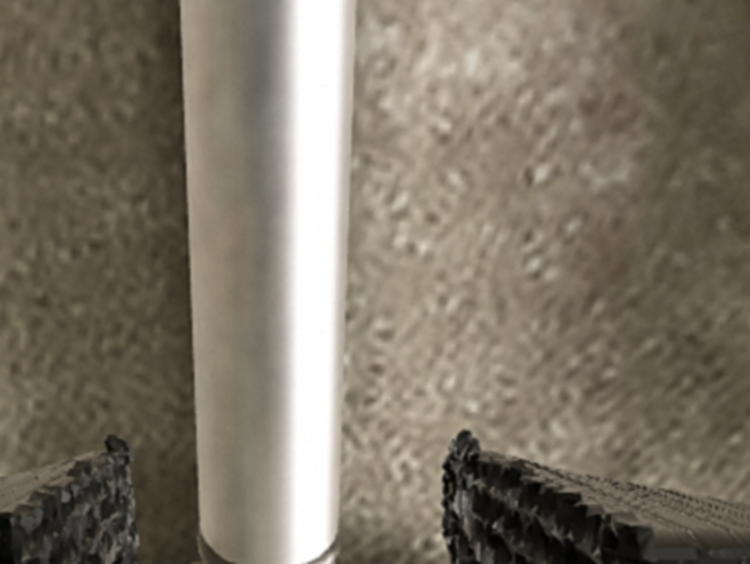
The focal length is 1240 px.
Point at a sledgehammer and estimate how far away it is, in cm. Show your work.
Pixel: (274, 227)
Edge pixels: (190, 276), (347, 276)
Size in the image = 347 − 190 = 157 px
Physical size ≈ 2.3 cm
Distance from the camera = focal length × physical size ÷ size in the image = 1240 × 2.3 ÷ 157 = 18.2 cm
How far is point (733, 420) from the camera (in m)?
0.23
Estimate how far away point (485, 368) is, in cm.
21.6
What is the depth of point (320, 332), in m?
0.18
